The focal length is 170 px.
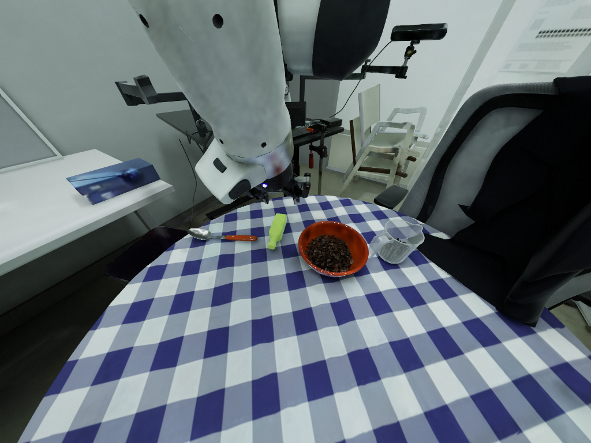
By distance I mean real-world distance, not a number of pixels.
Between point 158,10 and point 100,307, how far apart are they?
5.266 feet

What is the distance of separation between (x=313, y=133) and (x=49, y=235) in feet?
3.049

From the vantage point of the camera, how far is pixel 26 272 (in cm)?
93.3

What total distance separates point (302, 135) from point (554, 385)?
86.1 centimetres

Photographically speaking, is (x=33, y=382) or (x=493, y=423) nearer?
(x=493, y=423)

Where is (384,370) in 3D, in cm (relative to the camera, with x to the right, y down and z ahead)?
(14.7, 24.5, 28.2)

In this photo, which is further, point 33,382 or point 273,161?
point 33,382

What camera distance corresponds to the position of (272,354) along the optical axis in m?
0.296

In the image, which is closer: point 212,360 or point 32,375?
point 212,360

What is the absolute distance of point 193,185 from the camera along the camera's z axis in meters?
1.568

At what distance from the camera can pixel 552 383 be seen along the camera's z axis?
271 mm

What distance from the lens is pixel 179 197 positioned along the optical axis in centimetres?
150.0

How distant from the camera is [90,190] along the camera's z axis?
0.571 meters

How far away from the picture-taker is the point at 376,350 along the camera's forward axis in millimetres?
301

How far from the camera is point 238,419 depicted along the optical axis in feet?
0.791

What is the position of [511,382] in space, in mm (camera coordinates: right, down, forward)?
(343, 256, 272)

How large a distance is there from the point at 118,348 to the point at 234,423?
0.241 m
